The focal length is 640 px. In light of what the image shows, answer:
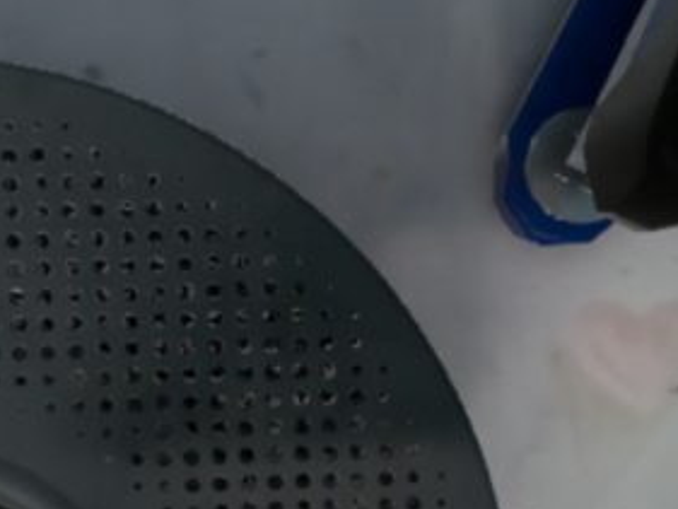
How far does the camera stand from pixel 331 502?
6.80 inches

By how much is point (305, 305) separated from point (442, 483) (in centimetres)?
3.8

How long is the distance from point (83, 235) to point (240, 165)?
0.091 feet

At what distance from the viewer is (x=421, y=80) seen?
0.17m

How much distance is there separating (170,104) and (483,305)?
3.94 inches

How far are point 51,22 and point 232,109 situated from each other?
5.3cm

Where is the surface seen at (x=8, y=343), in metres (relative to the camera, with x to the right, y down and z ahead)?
(-0.054, 0.015, 0.098)

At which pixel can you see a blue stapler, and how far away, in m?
(640,85), 0.127 m

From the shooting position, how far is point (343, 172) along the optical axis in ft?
0.56

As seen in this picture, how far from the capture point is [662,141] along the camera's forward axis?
11.7cm

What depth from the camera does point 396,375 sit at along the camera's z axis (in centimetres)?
10.7

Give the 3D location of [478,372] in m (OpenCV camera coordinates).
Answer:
(0.037, 0.032, 0.180)

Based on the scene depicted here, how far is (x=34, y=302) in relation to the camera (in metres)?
0.10

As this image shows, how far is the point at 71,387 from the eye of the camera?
0.10 meters

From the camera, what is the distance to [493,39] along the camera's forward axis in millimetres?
176
